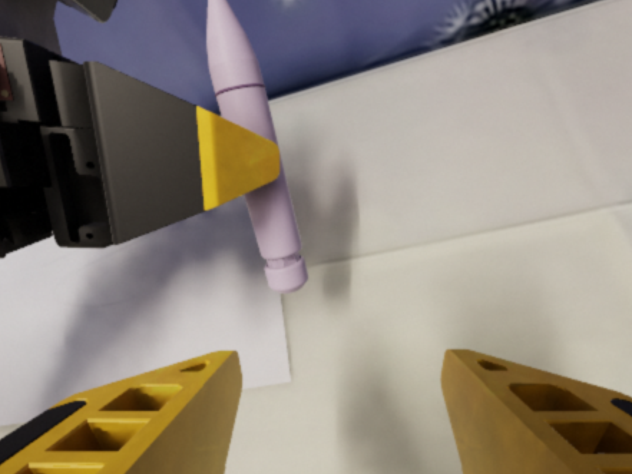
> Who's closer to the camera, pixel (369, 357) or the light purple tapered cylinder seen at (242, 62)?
the light purple tapered cylinder seen at (242, 62)
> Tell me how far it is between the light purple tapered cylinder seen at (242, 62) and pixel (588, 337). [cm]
23.3 cm
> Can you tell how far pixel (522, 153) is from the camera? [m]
0.245 m
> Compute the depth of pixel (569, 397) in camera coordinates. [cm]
6.1 cm
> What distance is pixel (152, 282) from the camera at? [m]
0.282 m
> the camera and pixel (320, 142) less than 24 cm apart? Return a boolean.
false
